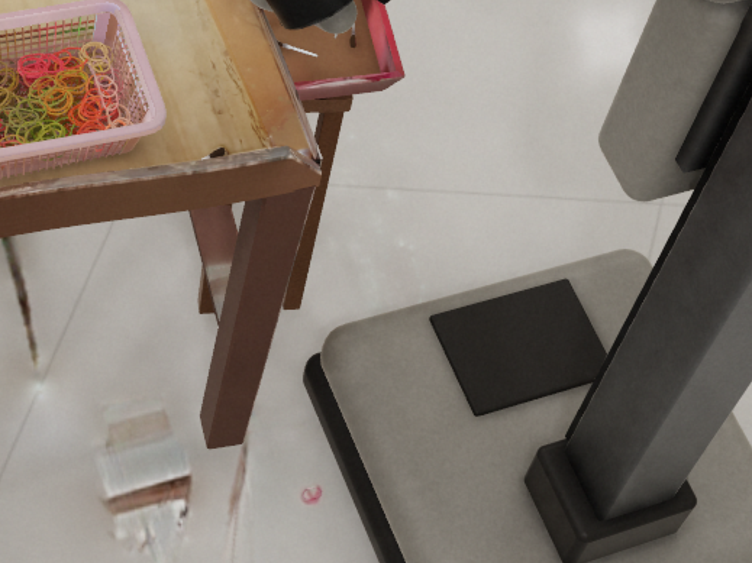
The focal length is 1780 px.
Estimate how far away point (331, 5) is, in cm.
145.4
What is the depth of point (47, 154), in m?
1.66
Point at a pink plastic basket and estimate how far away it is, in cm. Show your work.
Location: (107, 139)
Opposite edges: (9, 13), (41, 168)
Apparent size = √((41 - 9)² + (168 - 13)²) = 158 px
Actual size ≈ 15.7 cm
Distance = focal length · actual size / apparent size = 1780 · 15.7 / 158 = 176.9 cm
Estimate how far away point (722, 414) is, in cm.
188.6
